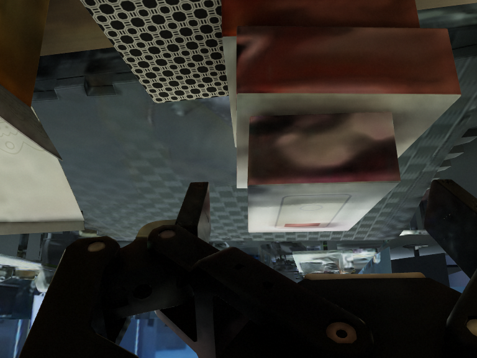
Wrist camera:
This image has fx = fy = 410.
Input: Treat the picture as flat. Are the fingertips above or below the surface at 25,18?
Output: Below.
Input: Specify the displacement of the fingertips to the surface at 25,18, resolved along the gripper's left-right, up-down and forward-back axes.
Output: Left by 5.1 inches, up by 2.6 inches, forward by 1.8 inches.
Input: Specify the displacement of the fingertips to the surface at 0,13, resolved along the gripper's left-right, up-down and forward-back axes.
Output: Left by 5.2 inches, up by 2.7 inches, forward by 1.2 inches.
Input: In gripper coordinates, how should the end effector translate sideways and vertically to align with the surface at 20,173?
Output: Left by 5.8 inches, down by 0.4 inches.
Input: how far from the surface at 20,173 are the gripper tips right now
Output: About 6.0 inches.
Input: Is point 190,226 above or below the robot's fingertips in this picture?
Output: Below.
